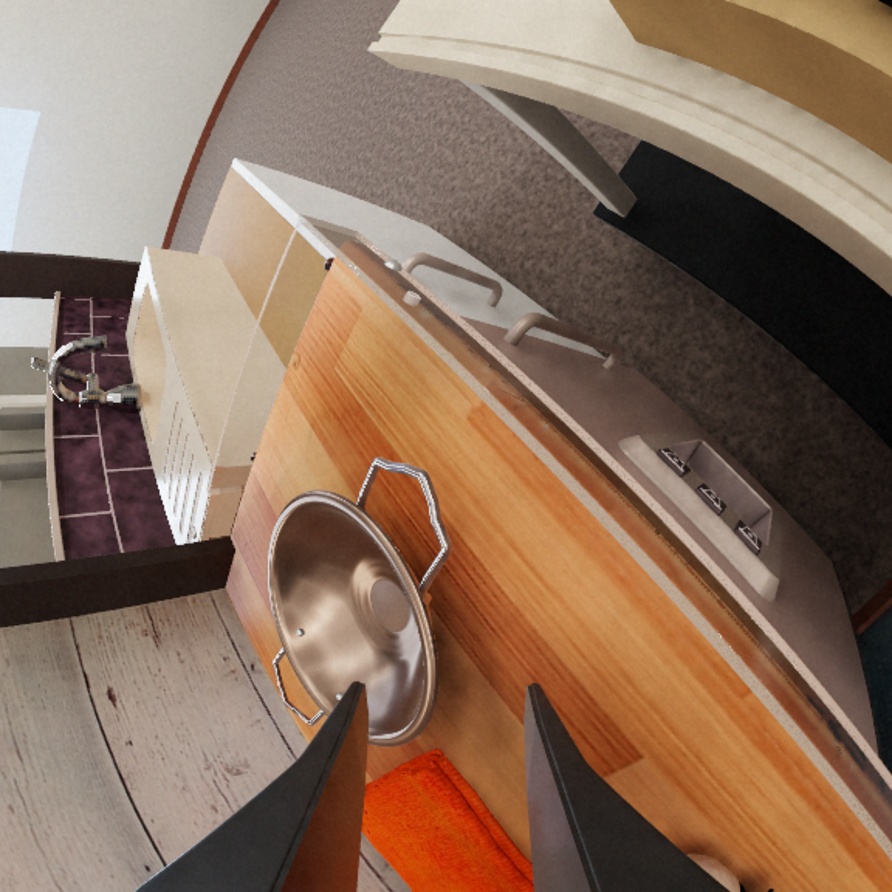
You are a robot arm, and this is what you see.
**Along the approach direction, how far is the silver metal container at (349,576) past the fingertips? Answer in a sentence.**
The fingertips would come level with the silver metal container at (349,576) after a forward move of 3.8 inches.

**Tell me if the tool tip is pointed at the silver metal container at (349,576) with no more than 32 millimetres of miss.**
No

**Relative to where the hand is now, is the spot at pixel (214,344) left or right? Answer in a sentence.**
Aligning the TCP with the spot at pixel (214,344) requires a shift to the left.

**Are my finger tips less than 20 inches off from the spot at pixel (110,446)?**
Yes

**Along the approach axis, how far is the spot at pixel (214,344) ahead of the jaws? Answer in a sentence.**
The gripper's remaining advance to be level with the spot at pixel (214,344) is 10.2 inches.

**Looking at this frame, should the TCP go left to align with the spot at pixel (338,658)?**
Yes

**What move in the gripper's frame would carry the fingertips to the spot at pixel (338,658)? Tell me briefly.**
You'd move 2.0 inches left, 1.8 inches down and 3.4 inches forward.

